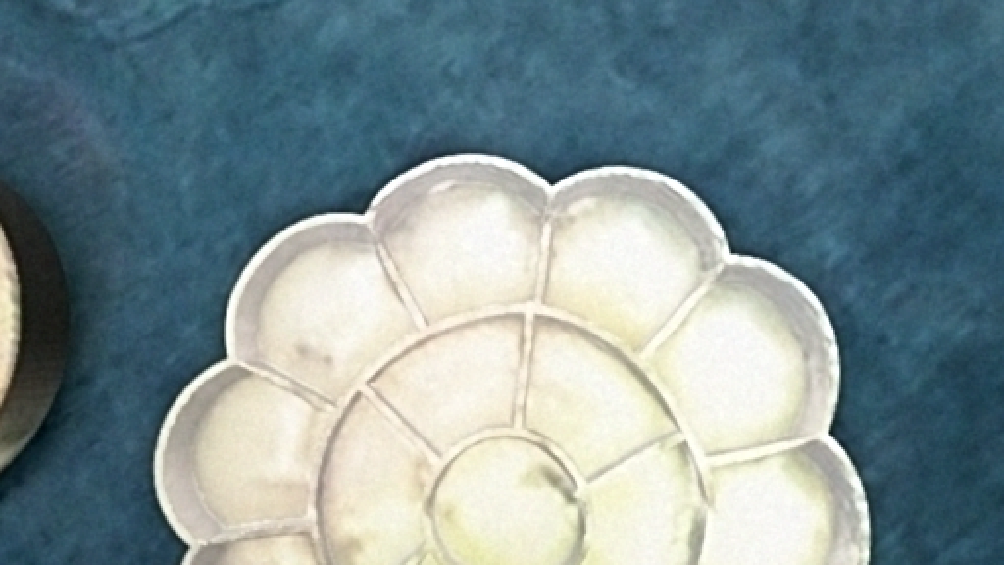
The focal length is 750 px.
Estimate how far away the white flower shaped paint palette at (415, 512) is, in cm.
18.4
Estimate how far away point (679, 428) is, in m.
0.19
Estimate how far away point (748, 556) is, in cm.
18.8
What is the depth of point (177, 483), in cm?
18.5
